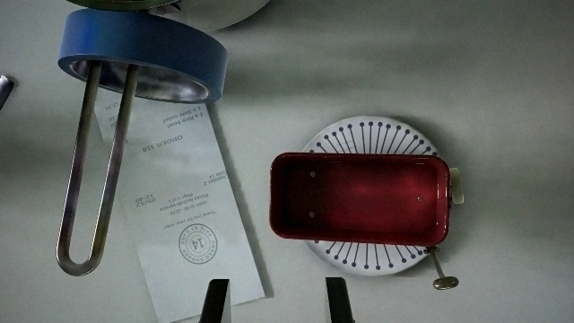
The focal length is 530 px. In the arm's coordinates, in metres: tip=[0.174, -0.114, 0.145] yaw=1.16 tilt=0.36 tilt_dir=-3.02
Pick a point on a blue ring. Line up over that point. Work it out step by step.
Blue ring: pixel (163, 48)
Going straight down, the gripper lands at: (322, 240)
Offset right in the picture ≈ -0.075 m
Offset up in the picture ≈ 0.102 m
Picture right, in the arm's axes = (cos(yaw), sin(yaw)) = (cos(1.16), sin(1.16)) = (0.399, 0.917)
Picture up, in the arm's axes = (-sin(yaw), cos(yaw)) = (-0.917, 0.399)
Move = offset right * picture right + offset up * picture up = -0.075 * (0.399, 0.917) + 0.102 * (-0.917, 0.399) = (-0.123, -0.028) m
New position = tip + move = (0.174, -0.114) + (-0.123, -0.028) = (0.051, -0.142) m
Length of the move = sqrt((-0.123)^2 + (-0.028)^2) = 0.126 m
Already lined up (within 0.02 m)? 0.126 >= 0.02, so no
